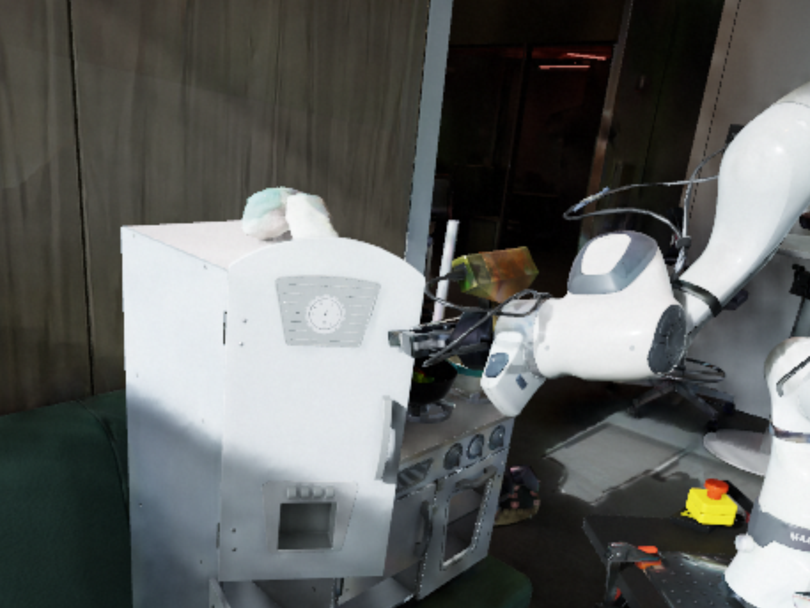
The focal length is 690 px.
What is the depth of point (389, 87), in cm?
188.4
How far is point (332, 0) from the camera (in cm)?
167.0
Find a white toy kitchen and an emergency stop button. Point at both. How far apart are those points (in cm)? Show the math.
White toy kitchen: at (312, 502), depth ≈ 99.5 cm
Emergency stop button: at (706, 504), depth ≈ 126.8 cm
Offset across the image ≈ 70.6 cm
Depth offset = 126.8 − 99.5 = 27.3 cm
Total distance = √(offset across the image² + depth offset²) = √(70.6² + 27.3²) = 75.7 cm
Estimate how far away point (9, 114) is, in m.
1.241
